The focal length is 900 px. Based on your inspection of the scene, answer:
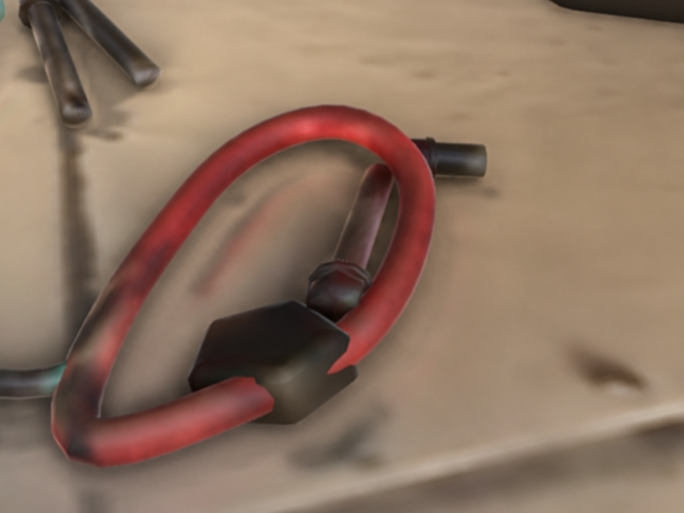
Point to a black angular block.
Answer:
(276,351)

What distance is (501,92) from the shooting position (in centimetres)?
21.4

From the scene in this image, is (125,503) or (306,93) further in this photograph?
(306,93)

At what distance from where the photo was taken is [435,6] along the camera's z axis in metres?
0.248

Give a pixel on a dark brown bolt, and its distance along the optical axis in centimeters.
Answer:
(108, 34), 21.9 centimeters

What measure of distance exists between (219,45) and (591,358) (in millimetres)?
129

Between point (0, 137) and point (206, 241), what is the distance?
0.060 m

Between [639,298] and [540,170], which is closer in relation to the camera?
[639,298]

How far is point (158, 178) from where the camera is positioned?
188 millimetres

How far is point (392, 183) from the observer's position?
180 mm

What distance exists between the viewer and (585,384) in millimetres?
148

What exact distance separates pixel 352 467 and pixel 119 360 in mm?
44

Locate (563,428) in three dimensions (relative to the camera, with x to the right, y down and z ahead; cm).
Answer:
(3.5, 2.7, 14.2)

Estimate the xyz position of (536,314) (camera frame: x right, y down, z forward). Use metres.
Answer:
(0.035, 0.010, 0.160)

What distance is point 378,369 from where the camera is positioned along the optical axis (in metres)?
0.150

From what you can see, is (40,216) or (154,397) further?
(40,216)

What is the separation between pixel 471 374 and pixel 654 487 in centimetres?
3.3

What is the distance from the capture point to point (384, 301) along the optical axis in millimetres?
147

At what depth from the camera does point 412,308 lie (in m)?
0.161
